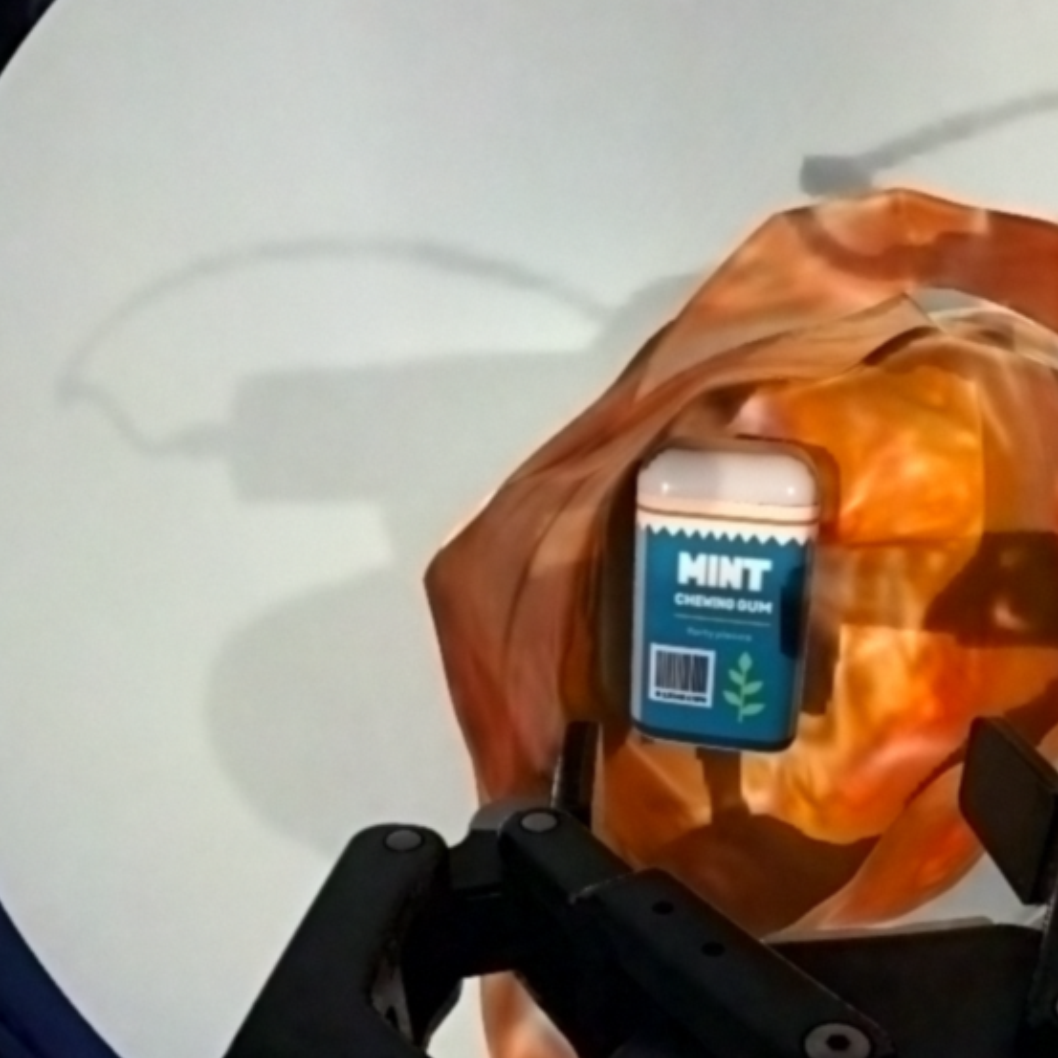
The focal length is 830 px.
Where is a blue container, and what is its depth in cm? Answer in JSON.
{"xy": [691, 511], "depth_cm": 24.2}
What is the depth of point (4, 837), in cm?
45.3
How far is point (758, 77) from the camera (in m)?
0.25
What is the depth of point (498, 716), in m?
0.25
